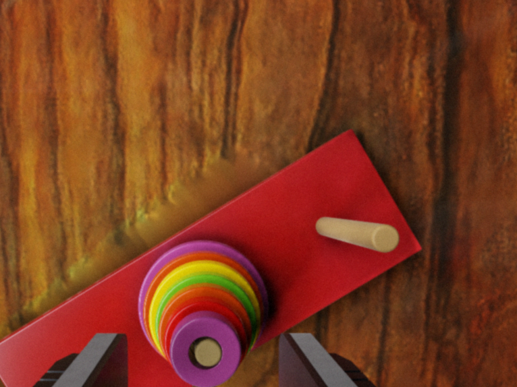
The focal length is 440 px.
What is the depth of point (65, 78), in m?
0.193
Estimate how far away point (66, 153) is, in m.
0.195
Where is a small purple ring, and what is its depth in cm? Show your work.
Location: (179, 348)
Endpoints: (169, 349), (241, 349)
Size in pixels = 241 - 169 = 72 px
Real size: about 2.0 cm
Distance = focal length * real size / size in pixels = 440 * 2.0 / 72 = 12.2 cm
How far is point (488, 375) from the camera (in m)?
0.200
